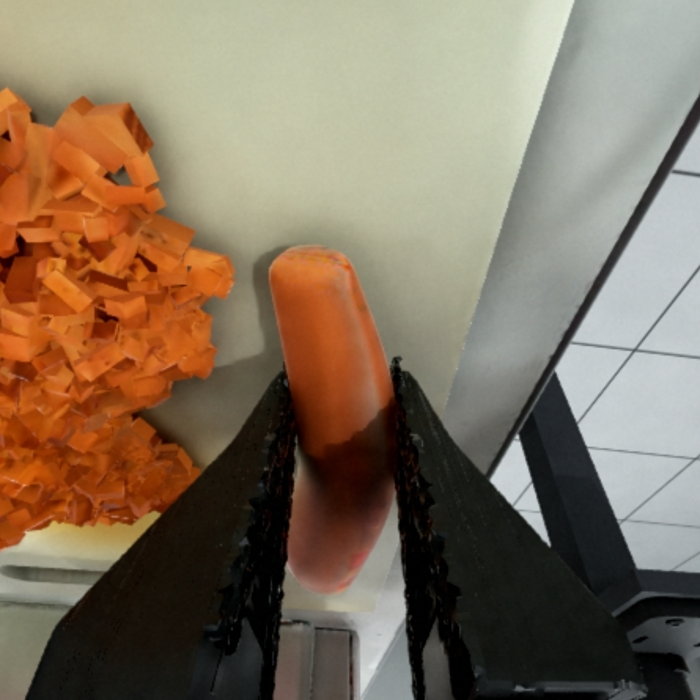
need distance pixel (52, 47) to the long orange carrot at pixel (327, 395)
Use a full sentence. The 3D distance between pixel (52, 47) and the long orange carrot at pixel (327, 395) comes to 0.088 m.
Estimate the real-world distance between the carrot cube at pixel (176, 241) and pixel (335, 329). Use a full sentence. The segment joining the carrot cube at pixel (176, 241) and pixel (335, 329) has a length of 0.045 m.
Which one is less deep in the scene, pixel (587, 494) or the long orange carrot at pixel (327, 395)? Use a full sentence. Looking at pixel (587, 494) and the long orange carrot at pixel (327, 395), the camera sits closer to the long orange carrot at pixel (327, 395).
